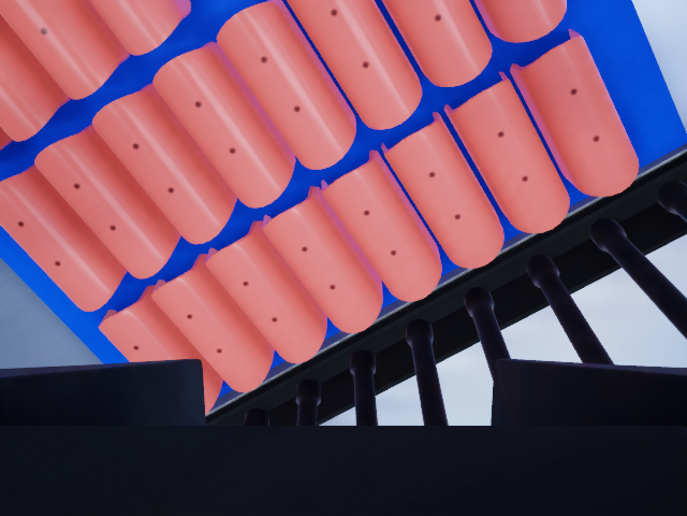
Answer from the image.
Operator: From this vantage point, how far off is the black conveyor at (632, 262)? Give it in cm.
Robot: 32.6 cm
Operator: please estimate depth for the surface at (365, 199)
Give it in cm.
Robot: 31.5 cm
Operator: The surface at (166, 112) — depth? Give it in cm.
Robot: 31.3 cm
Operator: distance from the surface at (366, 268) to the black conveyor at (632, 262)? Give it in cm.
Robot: 13.1 cm
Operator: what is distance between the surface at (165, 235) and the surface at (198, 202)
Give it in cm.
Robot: 2.9 cm
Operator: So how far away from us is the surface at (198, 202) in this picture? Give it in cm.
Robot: 31.6 cm
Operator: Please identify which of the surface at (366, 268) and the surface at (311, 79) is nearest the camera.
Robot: the surface at (311, 79)
